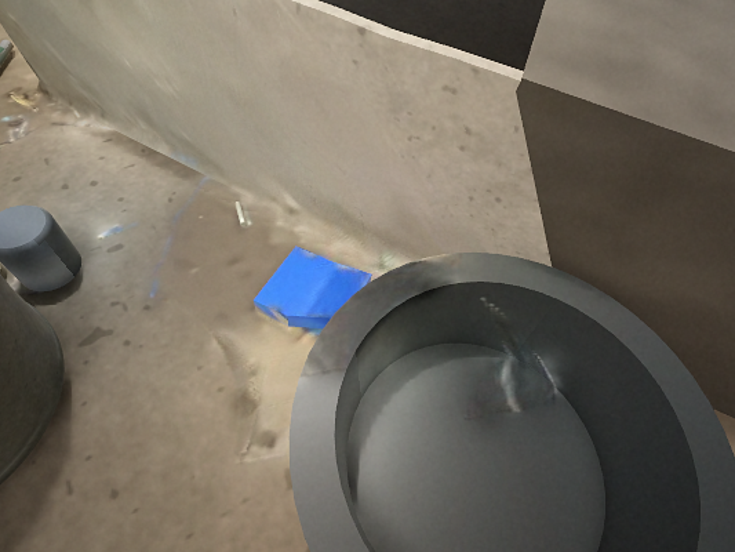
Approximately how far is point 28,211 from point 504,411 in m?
0.448

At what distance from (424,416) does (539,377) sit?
0.371ft

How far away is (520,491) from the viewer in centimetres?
35.9

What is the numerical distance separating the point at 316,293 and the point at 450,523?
0.215m

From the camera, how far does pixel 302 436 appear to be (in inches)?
11.13

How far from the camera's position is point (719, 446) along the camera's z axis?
11.98 inches

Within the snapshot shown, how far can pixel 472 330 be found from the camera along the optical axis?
1.341 ft

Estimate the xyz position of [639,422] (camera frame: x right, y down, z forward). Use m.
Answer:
(0.198, 0.107, 0.342)

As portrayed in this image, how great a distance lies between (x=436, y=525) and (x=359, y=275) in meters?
0.216

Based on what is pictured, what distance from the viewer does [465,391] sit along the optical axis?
0.400 meters

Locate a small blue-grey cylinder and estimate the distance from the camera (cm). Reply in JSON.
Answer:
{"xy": [32, 247], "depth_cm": 37.9}

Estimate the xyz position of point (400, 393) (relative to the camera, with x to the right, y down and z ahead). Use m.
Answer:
(0.028, 0.101, 0.393)

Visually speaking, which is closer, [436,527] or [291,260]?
[436,527]

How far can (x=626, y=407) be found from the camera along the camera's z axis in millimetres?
351

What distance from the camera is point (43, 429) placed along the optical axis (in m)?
0.352

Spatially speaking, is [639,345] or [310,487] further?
[639,345]

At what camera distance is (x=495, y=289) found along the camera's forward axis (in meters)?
0.365
